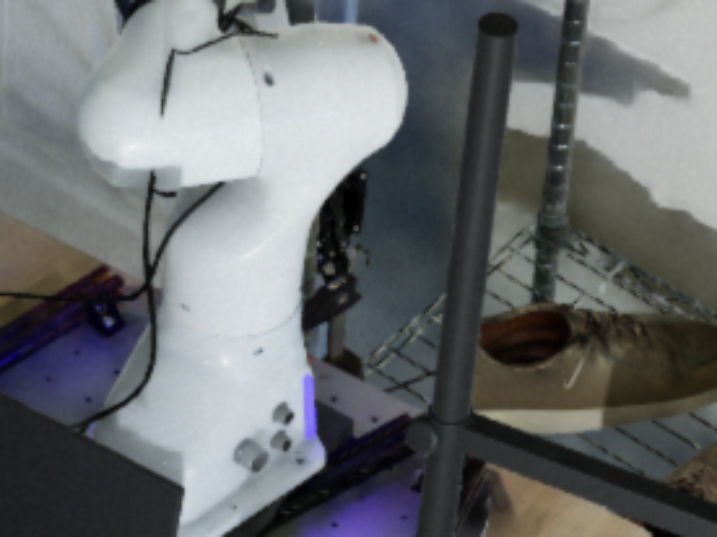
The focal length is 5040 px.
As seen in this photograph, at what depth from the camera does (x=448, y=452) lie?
3.617 m

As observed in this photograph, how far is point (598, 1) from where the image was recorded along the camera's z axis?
456.5 centimetres

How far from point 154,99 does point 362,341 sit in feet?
4.205

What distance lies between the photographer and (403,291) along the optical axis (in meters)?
4.960

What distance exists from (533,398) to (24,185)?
970 mm

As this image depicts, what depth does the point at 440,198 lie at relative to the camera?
4849 mm

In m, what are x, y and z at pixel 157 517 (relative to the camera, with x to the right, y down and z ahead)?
(-0.144, 0.178, 3.597)

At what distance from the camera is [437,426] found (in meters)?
3.603

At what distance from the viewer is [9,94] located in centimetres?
520.7

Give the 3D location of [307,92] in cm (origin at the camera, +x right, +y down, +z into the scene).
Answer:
(-3.8, -13.4, 381.2)

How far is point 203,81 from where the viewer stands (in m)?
3.797

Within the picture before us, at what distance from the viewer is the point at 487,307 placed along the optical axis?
4.892m
